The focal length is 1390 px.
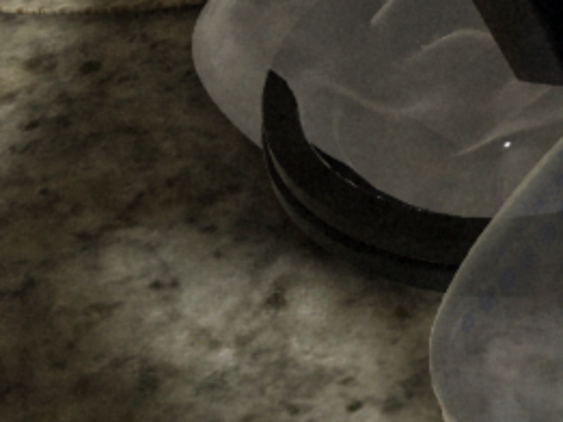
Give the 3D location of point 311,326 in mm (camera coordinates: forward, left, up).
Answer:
(364, -8, -30)

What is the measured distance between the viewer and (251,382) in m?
0.354

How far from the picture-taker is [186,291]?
15.10 inches

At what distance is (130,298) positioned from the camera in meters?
0.387

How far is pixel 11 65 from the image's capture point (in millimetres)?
485

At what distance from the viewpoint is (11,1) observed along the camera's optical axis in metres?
0.509

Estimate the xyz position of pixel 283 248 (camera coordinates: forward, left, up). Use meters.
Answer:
(0.388, -0.001, -0.010)

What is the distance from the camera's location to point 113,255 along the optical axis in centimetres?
40.1

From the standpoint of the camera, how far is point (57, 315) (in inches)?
15.27

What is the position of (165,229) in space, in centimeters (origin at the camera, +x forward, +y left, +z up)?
(40.5, 3.3, -0.5)

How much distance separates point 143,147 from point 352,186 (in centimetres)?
9.2

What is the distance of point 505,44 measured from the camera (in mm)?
138

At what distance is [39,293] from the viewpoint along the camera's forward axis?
1.298 feet
